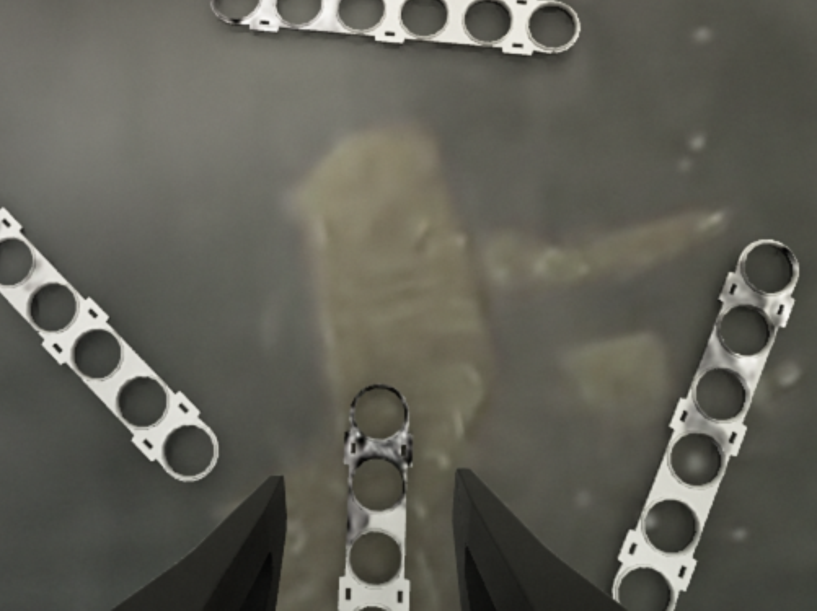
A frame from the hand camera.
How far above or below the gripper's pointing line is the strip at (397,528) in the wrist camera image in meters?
The strip at (397,528) is 0.035 metres down.

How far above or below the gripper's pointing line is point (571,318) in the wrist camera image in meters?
Point (571,318) is 0.017 metres up.

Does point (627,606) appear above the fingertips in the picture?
No.

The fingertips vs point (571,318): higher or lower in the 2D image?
The fingertips are lower in the 2D image.

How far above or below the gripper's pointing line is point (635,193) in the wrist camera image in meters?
Point (635,193) is 0.051 metres up.

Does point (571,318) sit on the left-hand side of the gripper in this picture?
No.

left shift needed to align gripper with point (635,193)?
No.

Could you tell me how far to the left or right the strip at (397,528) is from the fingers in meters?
0.008 metres to the right to line up with the strip at (397,528).

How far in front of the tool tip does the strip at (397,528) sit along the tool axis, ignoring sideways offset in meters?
The strip at (397,528) is 0.025 metres ahead.

